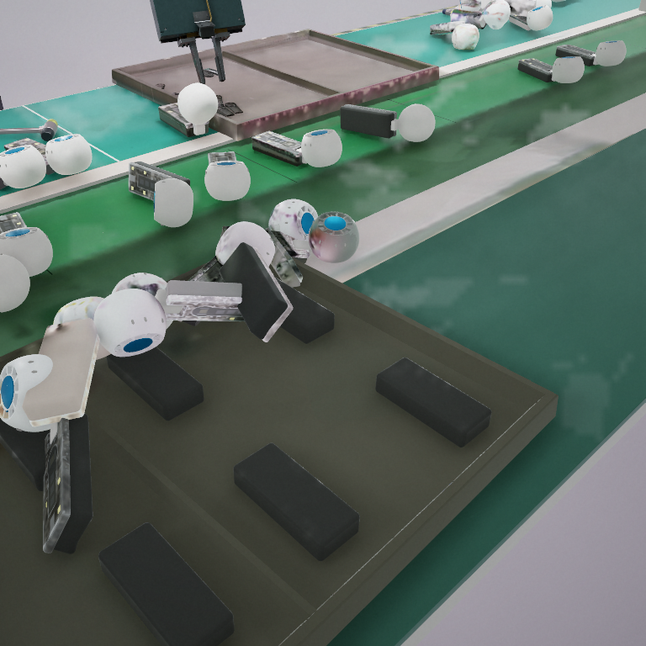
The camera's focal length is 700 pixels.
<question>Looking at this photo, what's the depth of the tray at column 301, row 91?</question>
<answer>Around 1401 millimetres</answer>
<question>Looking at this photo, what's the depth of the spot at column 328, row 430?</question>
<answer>Around 631 millimetres</answer>
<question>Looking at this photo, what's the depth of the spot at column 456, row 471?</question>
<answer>Around 594 millimetres</answer>
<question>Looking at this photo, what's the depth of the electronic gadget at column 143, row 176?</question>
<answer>Around 1010 millimetres</answer>
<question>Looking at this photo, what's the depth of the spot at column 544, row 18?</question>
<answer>Around 1791 millimetres</answer>
